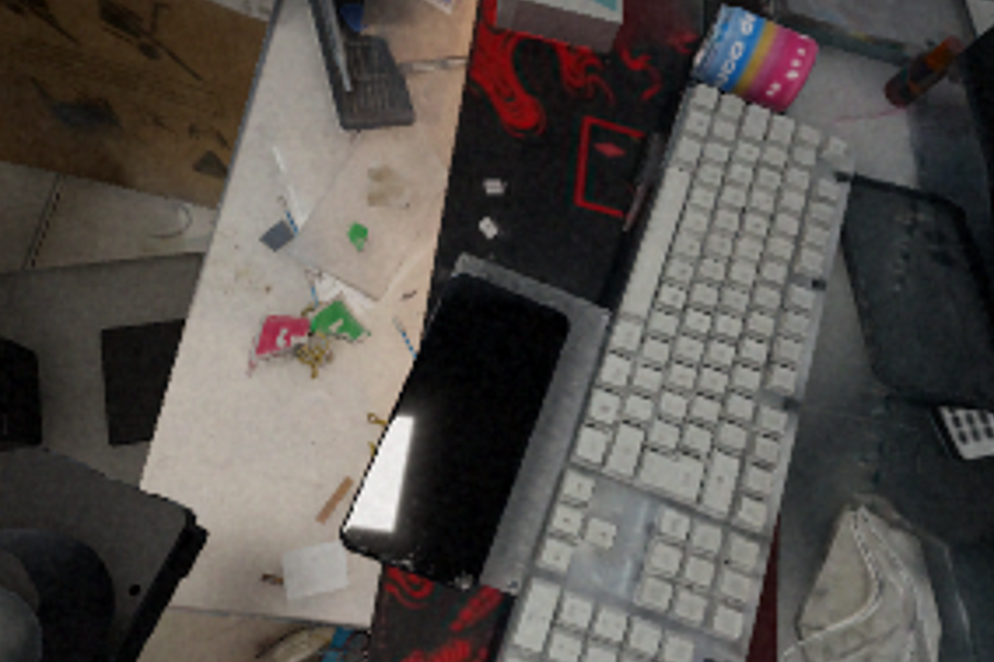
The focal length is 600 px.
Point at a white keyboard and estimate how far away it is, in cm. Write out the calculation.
Location: (764, 194)
Edges: (578, 419), (787, 473)
Apparent size = √((787 − 578)² + (473 − 419)²) = 216 px
Actual size ≈ 13.1 cm
Depth = focal length × actual size ÷ apparent size = 600 × 13.1 ÷ 216 = 36.4 cm
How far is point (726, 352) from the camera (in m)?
0.371
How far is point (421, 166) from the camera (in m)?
0.538
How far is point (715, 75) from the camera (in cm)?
42.0
